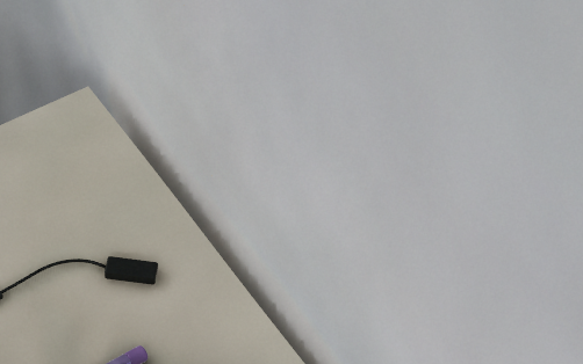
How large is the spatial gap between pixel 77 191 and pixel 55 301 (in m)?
0.181

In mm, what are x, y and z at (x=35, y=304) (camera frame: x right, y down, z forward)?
(-324, 155, 3916)

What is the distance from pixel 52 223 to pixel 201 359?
0.289 m

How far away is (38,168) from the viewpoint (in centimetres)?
405.6

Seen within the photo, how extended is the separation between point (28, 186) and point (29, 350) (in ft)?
0.870

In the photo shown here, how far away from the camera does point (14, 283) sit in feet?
12.876

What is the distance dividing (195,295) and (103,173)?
232mm

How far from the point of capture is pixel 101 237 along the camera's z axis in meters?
3.989

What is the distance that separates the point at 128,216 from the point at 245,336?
9.60 inches

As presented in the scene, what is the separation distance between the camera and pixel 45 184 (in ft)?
13.251

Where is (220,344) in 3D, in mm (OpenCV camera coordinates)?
(-90, 205, 3889)

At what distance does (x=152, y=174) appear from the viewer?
4058mm

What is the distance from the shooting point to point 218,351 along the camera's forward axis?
3.882 meters

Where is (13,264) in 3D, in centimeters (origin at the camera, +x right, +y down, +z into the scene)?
(-35.6, 10.6, 395.4)

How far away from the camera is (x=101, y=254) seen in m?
3.971

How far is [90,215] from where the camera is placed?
4.011 metres

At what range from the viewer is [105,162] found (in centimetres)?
406.7

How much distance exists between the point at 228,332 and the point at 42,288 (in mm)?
245
